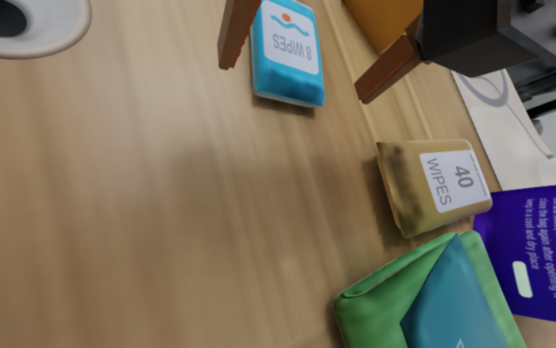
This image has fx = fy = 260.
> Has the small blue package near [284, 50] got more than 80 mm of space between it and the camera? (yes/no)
Yes.
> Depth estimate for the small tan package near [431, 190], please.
Approx. 193 mm.
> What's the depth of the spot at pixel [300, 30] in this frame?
Approx. 192 mm.
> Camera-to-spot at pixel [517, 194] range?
Approx. 262 mm.
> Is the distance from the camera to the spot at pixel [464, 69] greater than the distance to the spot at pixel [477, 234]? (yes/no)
No.
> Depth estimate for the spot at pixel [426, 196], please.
Approx. 188 mm.
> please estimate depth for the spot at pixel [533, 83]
Approx. 818 mm.
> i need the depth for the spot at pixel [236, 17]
Approx. 90 mm.
